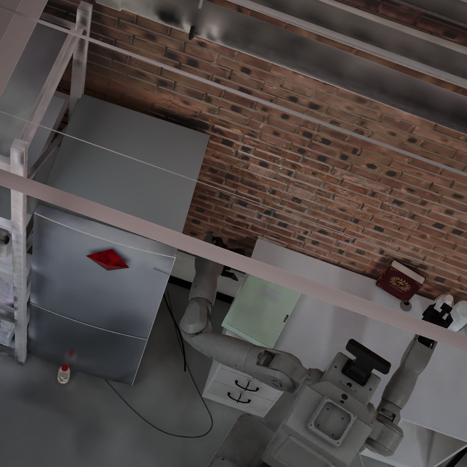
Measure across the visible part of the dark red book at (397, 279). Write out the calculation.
Actual size: about 16.9 cm
Endpoints: (384, 271), (417, 291)
Size in the image = sqrt((417 - 384)^2 + (291 - 271)^2) = 39 px
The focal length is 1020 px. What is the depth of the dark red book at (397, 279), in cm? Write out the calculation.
Depth = focal length * actual size / size in the image = 1020 * 16.9 / 39 = 442.0 cm
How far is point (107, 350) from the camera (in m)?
4.58
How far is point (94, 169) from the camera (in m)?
3.76
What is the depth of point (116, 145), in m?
3.82
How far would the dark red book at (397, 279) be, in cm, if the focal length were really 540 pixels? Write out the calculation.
Depth = focal length * actual size / size in the image = 540 * 16.9 / 39 = 234.0 cm
